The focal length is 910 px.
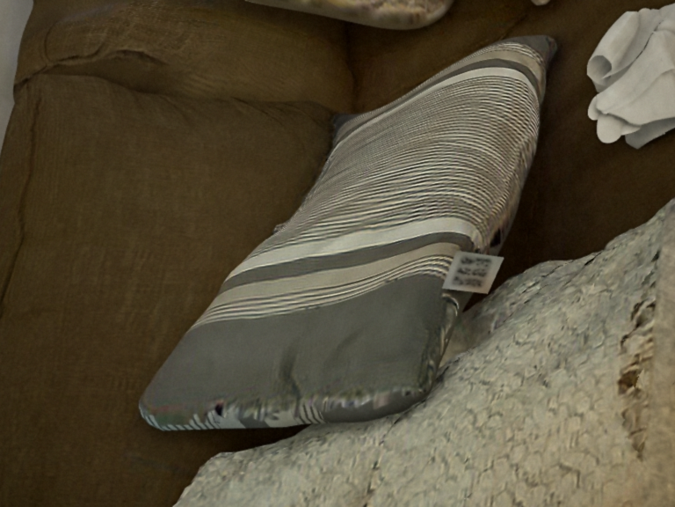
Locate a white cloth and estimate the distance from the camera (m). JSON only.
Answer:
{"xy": [640, 88], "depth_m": 0.943}

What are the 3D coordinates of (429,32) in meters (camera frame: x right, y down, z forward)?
(0.136, -0.327, 1.353)

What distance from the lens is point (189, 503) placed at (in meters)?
0.781

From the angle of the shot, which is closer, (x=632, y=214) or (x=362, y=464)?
(x=362, y=464)

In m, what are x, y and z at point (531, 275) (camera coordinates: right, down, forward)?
(0.172, 0.020, 0.814)

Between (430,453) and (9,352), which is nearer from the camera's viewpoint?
(430,453)

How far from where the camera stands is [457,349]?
0.866 m

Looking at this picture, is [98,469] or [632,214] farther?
[632,214]

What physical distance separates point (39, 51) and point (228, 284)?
0.562m

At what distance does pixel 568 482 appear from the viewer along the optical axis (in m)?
0.573

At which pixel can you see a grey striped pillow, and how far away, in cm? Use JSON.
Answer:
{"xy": [362, 350], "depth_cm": 74.6}

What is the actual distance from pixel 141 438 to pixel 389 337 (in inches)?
11.40

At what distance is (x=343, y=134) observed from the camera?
121.5cm

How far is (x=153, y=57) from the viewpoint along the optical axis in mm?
1263

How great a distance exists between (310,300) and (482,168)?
219mm

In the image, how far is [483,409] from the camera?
666 mm

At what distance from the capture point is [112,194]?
1.073 metres

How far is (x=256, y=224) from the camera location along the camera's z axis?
1073 millimetres

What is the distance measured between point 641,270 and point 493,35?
2.376 feet
